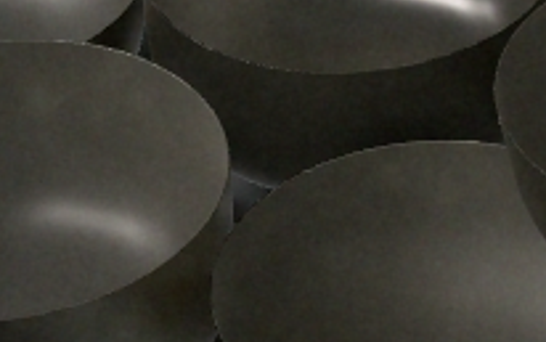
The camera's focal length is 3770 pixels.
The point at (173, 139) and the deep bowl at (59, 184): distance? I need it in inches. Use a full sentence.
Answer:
The vector from the point at (173, 139) to the deep bowl at (59, 184) has a length of 1.7 in.
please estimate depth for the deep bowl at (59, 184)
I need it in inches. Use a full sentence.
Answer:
The depth of the deep bowl at (59, 184) is 44.2 in.
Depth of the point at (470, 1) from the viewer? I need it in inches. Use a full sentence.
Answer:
In this image, the depth of the point at (470, 1) is roughly 46.8 in.
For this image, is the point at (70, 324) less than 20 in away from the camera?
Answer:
No.
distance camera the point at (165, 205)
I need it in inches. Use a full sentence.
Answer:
The camera is separated from the point at (165, 205) by 43.6 in.
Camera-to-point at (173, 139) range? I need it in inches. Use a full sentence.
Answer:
The point at (173, 139) lies at roughly 43.4 in from the camera.
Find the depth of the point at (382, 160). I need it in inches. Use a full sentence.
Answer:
Judging by eye, the point at (382, 160) is 42.6 in from the camera.
